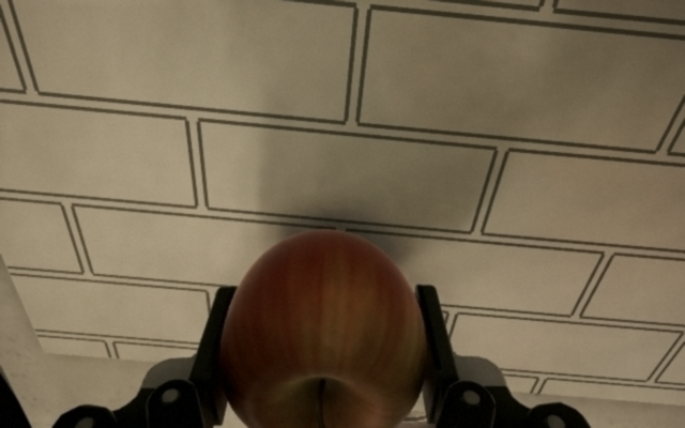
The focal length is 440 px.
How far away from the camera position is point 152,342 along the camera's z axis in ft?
0.647

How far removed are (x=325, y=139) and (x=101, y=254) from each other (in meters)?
0.101

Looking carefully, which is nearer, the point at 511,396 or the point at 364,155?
the point at 511,396

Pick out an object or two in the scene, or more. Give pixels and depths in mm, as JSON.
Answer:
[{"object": "red apple", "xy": [288, 327], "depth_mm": 109}]

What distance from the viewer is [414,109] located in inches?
5.27

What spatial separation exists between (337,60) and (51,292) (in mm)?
152

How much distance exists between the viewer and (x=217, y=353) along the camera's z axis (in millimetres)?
122

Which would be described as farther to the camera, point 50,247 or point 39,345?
point 39,345

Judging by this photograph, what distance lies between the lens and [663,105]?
0.131m

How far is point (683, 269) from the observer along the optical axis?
6.46 inches

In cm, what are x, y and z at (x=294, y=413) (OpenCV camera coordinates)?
(-1.4, 5.8, 12.6)

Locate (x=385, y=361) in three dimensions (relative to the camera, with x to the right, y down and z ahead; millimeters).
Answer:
(11, 37, 111)

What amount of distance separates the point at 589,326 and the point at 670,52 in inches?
4.34

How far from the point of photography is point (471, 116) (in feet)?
0.441

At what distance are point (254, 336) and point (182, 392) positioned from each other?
0.070 feet

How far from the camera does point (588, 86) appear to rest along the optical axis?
5.05 inches

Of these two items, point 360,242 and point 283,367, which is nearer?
point 283,367

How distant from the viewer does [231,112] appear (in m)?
0.136
